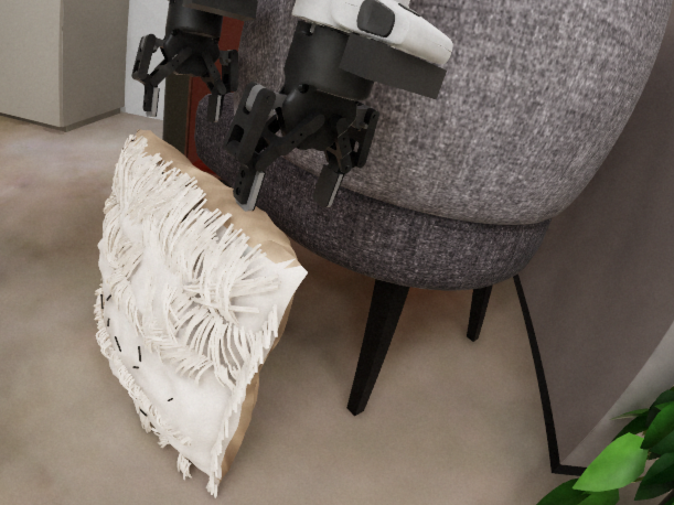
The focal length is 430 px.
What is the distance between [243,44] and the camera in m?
0.577

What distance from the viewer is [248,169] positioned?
0.322 metres

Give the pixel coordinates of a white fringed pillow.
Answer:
(209,257)

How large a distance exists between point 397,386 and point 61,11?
1.830m

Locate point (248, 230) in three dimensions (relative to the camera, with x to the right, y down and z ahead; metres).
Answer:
(-0.092, -0.022, 0.435)

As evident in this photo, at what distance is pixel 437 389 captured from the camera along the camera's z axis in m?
0.863

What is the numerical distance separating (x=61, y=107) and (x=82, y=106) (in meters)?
0.143

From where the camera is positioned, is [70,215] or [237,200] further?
[70,215]

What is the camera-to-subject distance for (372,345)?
714 mm

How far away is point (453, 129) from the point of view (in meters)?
0.444

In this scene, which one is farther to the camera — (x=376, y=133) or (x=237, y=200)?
(x=376, y=133)

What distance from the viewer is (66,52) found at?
141.3 centimetres

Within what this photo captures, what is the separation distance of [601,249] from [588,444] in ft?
1.265

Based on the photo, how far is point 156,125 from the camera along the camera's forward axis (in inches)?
75.46

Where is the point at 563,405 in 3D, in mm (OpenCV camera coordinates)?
(472, 322, 765)

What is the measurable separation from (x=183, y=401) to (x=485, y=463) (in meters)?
0.572

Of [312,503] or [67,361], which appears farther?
[67,361]

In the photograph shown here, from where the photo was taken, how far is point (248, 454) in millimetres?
645
